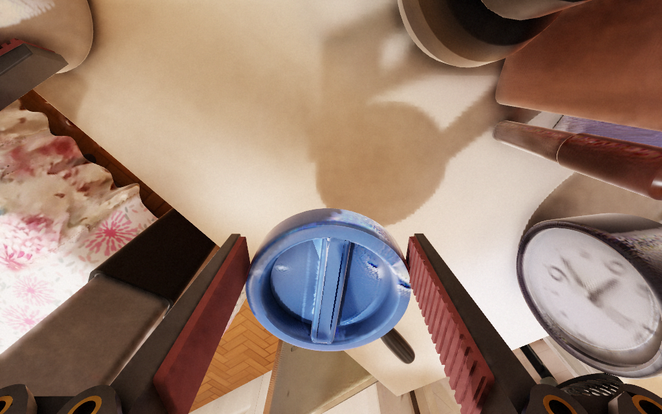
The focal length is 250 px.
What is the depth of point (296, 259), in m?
0.13
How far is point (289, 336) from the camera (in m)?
0.14
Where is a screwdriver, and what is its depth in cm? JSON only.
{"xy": [402, 345], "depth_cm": 25.1}
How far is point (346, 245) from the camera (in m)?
0.12
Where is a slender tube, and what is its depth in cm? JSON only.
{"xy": [549, 140], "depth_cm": 12.9}
